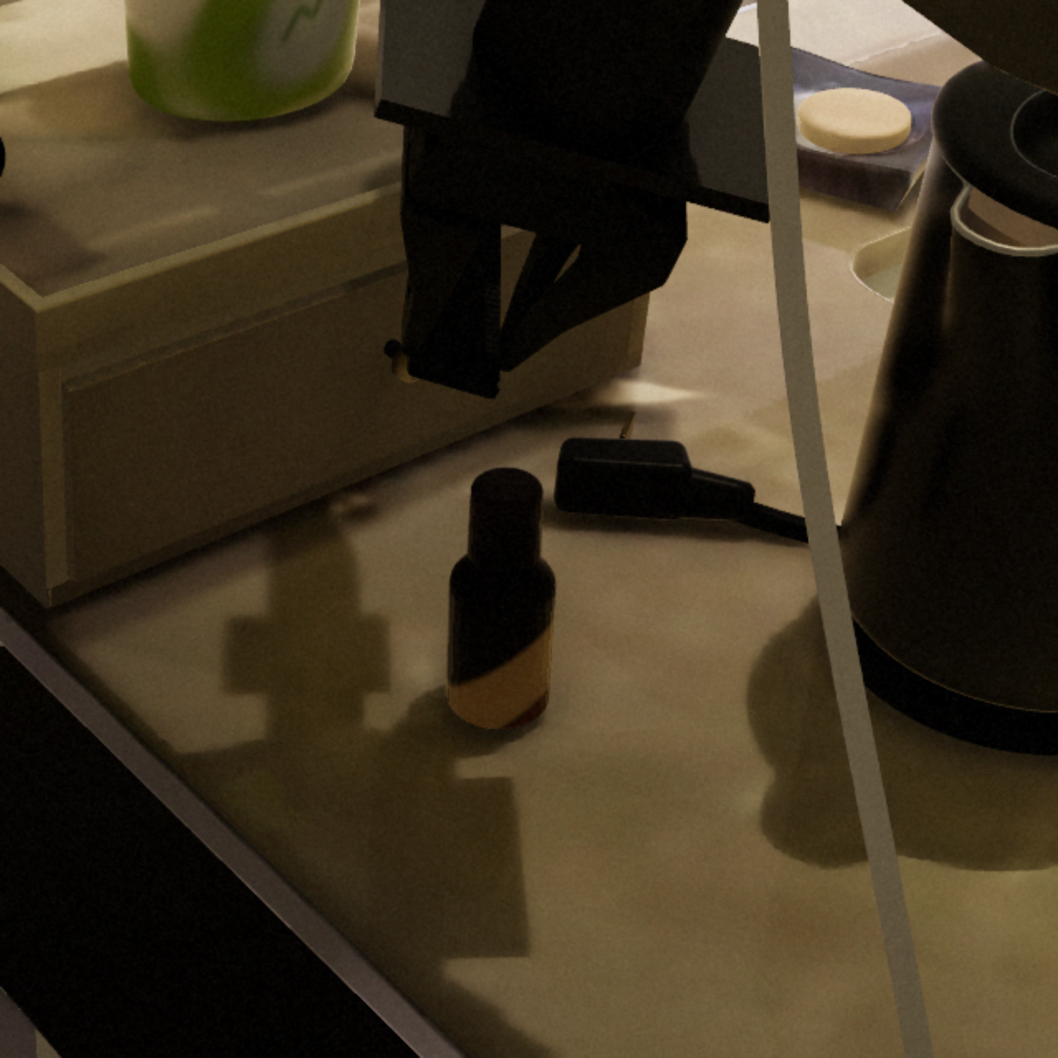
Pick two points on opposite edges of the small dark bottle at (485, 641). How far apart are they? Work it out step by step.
Actual size ~ 3.1 cm
Edge pixels: (448, 640), (551, 644)
Apparent size = sqrt((551 - 448)**2 + (644 - 640)**2) = 103 px
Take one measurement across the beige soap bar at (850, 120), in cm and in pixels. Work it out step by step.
Actual size ~ 4.9 cm
Edge pixels: (796, 120), (910, 120)
Apparent size = 910 - 796 = 114 px
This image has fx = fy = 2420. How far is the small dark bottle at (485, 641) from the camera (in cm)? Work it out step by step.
Depth = focal length * actual size / apparent size = 2420 * 3.1 / 103 = 72.8 cm
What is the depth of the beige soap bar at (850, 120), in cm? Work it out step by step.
Depth = focal length * actual size / apparent size = 2420 * 4.9 / 114 = 104.0 cm
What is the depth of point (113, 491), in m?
0.75
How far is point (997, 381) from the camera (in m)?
0.68
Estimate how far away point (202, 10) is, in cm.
78.7
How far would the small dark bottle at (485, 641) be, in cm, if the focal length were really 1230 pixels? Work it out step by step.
Depth = focal length * actual size / apparent size = 1230 * 3.1 / 103 = 37.0 cm
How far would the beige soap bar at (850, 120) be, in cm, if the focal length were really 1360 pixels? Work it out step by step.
Depth = focal length * actual size / apparent size = 1360 * 4.9 / 114 = 58.5 cm
